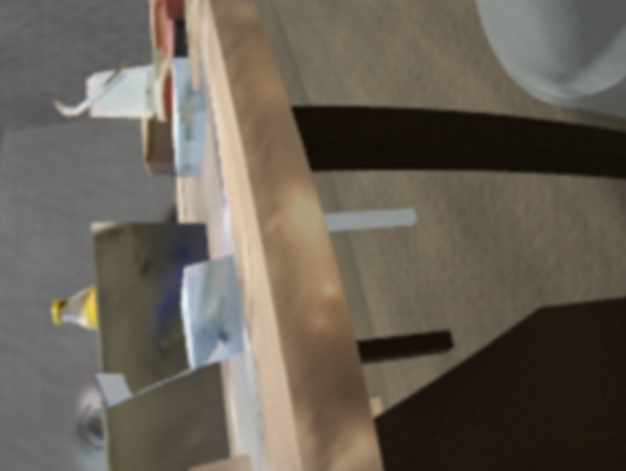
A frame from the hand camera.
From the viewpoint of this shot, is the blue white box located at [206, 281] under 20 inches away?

Yep

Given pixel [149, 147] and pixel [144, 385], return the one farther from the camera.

Pixel [149, 147]

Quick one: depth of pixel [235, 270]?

10.1 inches

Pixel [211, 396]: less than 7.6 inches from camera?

Nope

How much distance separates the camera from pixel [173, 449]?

14.0 inches

